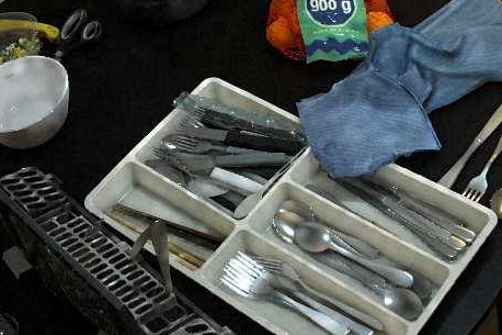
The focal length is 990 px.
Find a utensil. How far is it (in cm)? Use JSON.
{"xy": [206, 134], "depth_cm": 146.5}
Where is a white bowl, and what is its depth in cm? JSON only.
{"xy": [12, 102], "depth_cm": 162.7}
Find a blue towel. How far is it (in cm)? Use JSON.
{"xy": [360, 122], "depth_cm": 138.2}
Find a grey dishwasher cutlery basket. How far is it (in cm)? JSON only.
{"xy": [103, 276], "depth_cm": 127.2}
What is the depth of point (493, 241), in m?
1.272
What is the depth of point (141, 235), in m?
1.181
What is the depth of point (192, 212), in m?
1.391
